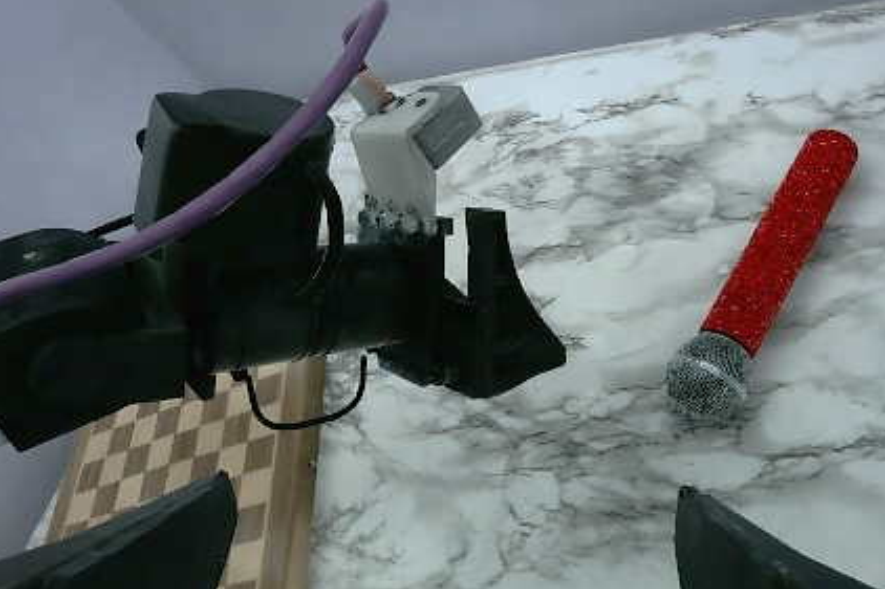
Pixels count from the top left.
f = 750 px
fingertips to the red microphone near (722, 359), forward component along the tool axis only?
24.7 cm
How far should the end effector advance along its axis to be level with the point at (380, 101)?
28.5 cm
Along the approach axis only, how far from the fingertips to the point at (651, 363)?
29.7 cm
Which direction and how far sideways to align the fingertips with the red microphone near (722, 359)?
right 13.9 cm
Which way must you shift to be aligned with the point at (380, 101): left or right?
left
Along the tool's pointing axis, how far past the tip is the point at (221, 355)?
15.1 cm
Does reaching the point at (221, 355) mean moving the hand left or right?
left
